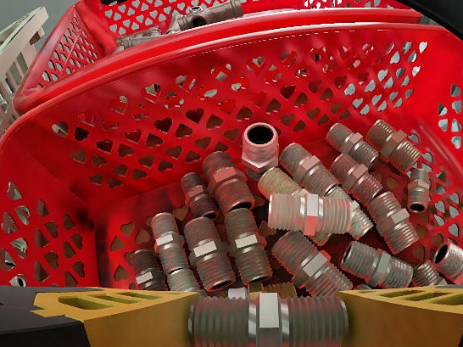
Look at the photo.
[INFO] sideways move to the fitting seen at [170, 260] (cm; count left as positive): +5.4
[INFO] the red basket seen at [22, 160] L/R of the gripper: left
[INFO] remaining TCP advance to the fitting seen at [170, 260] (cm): 5.4
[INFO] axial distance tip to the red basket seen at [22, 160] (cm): 2.6
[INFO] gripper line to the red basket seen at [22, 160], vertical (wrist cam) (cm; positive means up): +5.5
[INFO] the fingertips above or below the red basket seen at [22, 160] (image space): below
